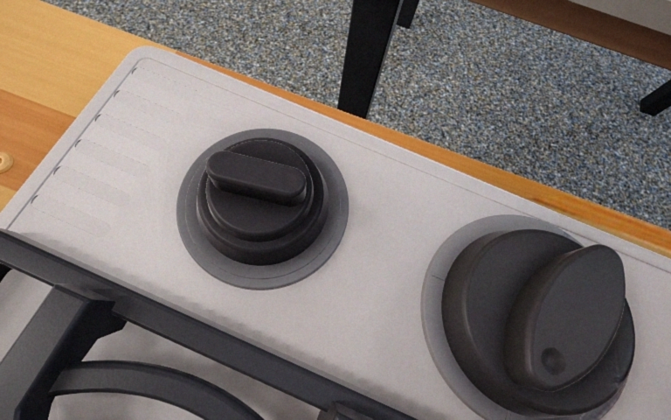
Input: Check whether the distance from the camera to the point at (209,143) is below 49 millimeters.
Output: Nope.
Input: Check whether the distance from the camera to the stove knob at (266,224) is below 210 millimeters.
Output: Yep.
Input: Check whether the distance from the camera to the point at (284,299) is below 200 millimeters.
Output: Yep.
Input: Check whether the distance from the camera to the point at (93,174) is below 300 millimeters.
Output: Yep.
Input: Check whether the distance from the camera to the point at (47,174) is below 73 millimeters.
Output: Nope.
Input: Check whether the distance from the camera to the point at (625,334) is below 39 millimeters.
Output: Nope.
